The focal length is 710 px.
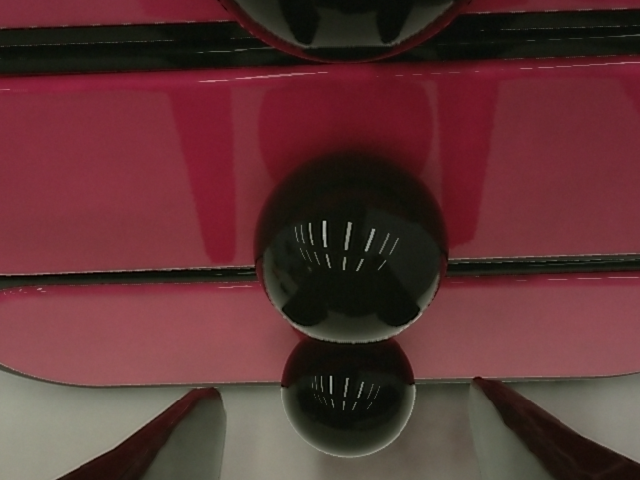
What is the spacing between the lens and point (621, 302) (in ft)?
0.508

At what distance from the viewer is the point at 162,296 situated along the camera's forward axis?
15.2 centimetres

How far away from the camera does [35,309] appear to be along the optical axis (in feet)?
0.513

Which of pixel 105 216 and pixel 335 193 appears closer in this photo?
pixel 335 193

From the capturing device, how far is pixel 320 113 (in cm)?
10.6

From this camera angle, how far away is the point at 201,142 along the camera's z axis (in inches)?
4.36

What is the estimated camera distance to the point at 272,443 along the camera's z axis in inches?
7.59

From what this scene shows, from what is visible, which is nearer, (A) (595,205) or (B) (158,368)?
(A) (595,205)

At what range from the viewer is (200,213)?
12.6cm

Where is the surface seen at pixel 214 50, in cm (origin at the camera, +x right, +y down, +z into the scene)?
(-1.5, -2.6, 9.9)

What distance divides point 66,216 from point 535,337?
0.109 meters

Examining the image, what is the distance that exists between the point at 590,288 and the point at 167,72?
0.324 feet

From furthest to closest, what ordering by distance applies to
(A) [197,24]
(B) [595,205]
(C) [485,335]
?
(C) [485,335] → (B) [595,205] → (A) [197,24]

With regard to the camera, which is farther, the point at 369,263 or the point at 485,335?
the point at 485,335

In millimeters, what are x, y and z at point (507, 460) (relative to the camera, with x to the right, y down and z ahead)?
(30, 35, 113)

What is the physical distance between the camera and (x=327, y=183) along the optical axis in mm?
102

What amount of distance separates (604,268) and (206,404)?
3.36 inches

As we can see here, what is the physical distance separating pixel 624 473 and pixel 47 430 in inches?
6.25

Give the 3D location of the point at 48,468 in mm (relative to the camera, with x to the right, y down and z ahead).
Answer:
(-74, 62, 191)

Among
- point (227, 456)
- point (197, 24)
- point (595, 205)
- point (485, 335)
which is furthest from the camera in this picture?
point (227, 456)

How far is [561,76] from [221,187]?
0.056 m

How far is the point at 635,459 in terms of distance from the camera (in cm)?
18.7

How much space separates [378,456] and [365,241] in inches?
4.30
